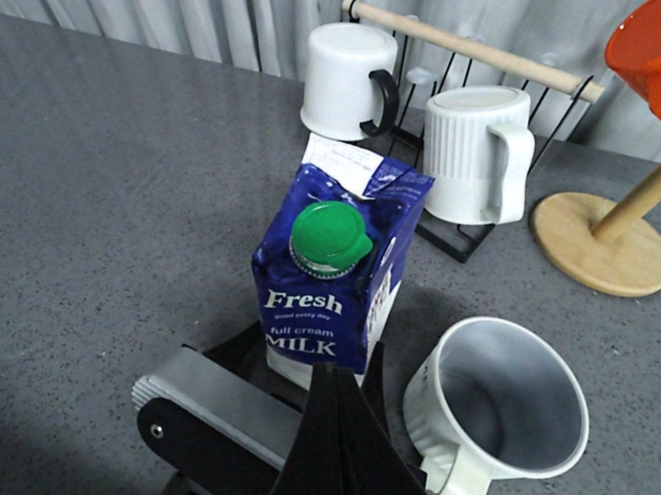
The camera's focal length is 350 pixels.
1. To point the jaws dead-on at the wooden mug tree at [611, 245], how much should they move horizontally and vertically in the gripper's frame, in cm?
right 30.9 centimetres; down 5.6 centimetres
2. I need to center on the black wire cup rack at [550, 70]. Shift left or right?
right
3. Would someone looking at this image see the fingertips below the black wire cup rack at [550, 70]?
yes
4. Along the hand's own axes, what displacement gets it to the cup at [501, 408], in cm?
right 14.0 centimetres; down 13.5 centimetres; forward 11.7 centimetres
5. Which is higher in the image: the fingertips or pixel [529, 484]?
the fingertips
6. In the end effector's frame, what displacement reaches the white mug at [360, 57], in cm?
right 4.1 centimetres; up 12.4 centimetres; forward 24.5 centimetres
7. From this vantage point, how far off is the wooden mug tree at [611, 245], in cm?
about 35.9 centimetres
